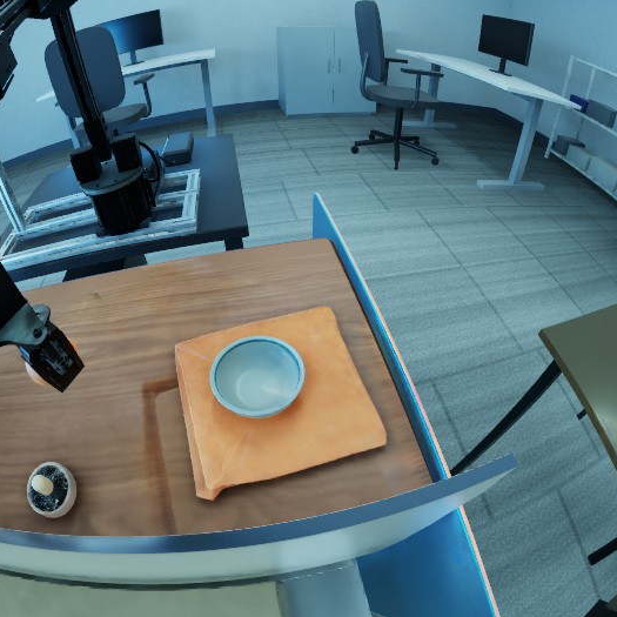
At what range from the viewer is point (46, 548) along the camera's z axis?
0.188ft

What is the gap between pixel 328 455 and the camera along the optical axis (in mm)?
239

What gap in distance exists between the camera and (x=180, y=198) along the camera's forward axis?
1.773ft

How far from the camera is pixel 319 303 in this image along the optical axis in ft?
1.163

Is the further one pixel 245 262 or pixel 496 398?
pixel 496 398

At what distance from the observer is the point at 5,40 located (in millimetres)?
99

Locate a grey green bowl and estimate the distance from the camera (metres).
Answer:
(247, 381), 0.280 metres

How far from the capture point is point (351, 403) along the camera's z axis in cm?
26.9

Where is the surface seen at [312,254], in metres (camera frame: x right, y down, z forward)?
(0.004, -0.063, 0.410)

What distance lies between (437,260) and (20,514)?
162.4cm

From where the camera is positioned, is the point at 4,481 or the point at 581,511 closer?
the point at 4,481

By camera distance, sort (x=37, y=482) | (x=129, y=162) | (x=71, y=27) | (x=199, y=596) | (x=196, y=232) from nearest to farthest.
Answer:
(x=199, y=596)
(x=37, y=482)
(x=71, y=27)
(x=129, y=162)
(x=196, y=232)

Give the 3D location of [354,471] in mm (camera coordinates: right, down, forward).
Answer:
(34, 118, 237)

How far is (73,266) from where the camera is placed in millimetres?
476

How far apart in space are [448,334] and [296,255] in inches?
39.07

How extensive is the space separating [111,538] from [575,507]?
4.058 feet

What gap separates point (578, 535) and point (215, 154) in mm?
1434

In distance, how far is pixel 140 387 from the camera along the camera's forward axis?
28.2cm
